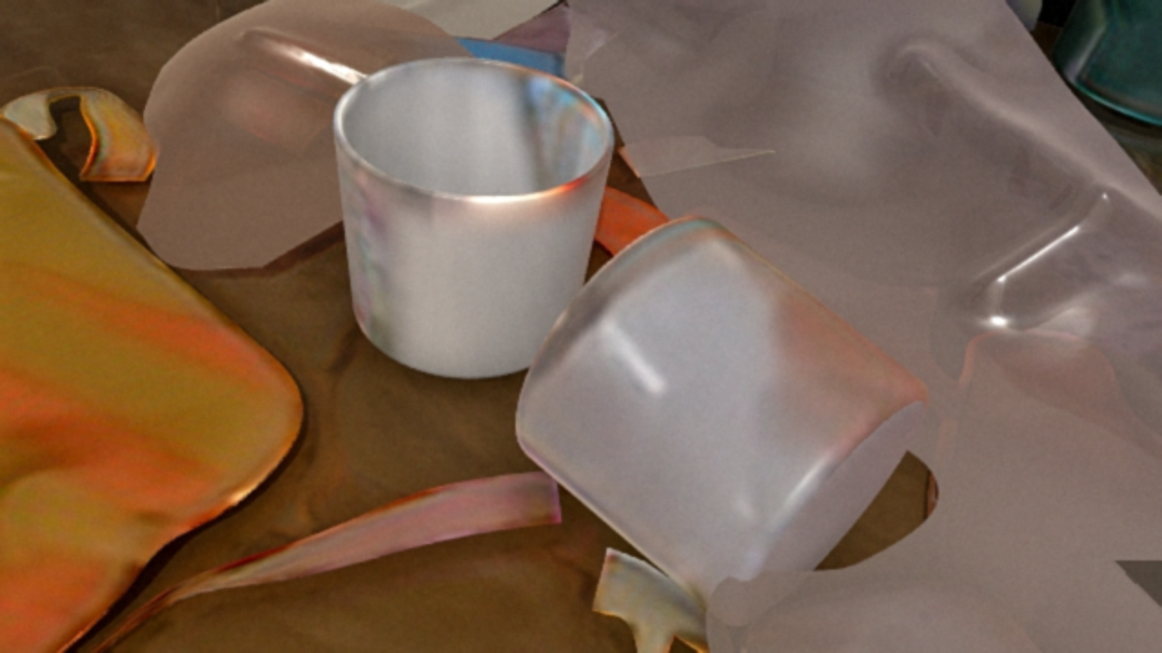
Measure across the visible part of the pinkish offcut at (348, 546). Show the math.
Physical span ≈ 5.7 cm
Endpoints: (143, 604), (557, 488)
Span in pixels = √((557 - 143)² + (604 - 488)²) = 430 px
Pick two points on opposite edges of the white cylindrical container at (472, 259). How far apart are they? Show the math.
Physical span ≈ 5.6 cm
Endpoints: (472, 58), (472, 379)
Span in pixels = 379 - 58 = 321 px
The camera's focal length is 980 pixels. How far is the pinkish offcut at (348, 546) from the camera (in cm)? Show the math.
Distance = focal length × physical span / span in pixels = 980 × 5.7 / 430 = 13.0 cm
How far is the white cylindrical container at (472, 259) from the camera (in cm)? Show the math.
Distance = focal length × physical span / span in pixels = 980 × 5.6 / 321 = 17.1 cm
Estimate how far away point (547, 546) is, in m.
0.140
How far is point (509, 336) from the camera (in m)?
0.157
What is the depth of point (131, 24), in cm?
24.3
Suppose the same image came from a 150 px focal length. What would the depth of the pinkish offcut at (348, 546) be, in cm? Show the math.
Distance = focal length × physical span / span in pixels = 150 × 5.7 / 430 = 2.0 cm
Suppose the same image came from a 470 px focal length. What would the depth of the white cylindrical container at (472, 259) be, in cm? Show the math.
Distance = focal length × physical span / span in pixels = 470 × 5.6 / 321 = 8.2 cm
